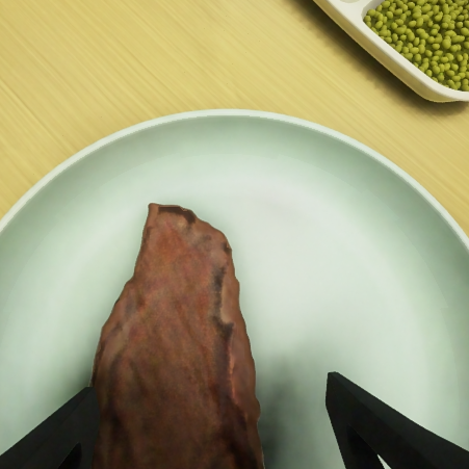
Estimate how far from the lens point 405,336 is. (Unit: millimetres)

136mm.

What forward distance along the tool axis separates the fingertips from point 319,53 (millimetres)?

113mm.

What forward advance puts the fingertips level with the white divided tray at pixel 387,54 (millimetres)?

88mm.

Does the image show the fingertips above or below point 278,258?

Below.

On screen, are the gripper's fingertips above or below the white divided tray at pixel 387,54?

Below.

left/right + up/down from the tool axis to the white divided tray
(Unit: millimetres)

92mm to the right / 122mm up.

